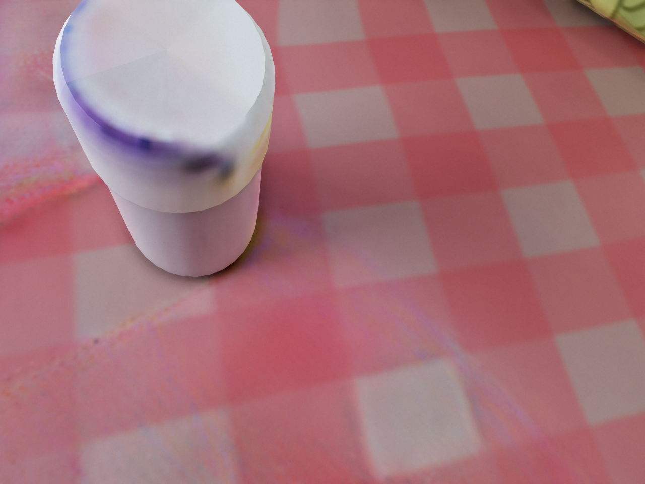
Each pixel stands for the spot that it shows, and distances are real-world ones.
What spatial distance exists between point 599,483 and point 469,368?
0.170 feet

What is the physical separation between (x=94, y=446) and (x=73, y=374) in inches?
0.84

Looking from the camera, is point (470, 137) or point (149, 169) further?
point (470, 137)

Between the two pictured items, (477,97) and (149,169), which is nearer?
(149,169)

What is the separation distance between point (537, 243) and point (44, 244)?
0.176 m

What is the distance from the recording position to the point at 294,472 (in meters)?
0.132

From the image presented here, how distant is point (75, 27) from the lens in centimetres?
9.7

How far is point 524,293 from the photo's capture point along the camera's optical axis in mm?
170

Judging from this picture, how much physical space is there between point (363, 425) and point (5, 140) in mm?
154

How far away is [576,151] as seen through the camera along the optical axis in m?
0.205

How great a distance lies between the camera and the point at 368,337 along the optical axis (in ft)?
0.501

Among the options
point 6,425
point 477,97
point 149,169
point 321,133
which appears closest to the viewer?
point 149,169

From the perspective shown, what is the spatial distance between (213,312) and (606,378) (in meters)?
0.137

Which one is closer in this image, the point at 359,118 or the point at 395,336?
the point at 395,336

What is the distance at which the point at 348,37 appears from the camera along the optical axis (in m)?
0.211

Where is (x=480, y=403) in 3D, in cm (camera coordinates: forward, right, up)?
(15.0, 5.1, -5.2)

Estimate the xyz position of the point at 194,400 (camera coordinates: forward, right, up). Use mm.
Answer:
(136, -38, -46)

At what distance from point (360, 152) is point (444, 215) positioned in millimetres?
41

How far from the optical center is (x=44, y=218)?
151 millimetres

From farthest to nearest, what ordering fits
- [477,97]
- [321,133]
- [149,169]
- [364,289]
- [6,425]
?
[477,97]
[321,133]
[364,289]
[6,425]
[149,169]

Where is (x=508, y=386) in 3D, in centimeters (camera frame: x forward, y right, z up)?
(15.3, 6.2, -4.8)

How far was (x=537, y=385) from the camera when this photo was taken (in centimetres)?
15.5

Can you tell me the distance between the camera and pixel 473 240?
176 millimetres
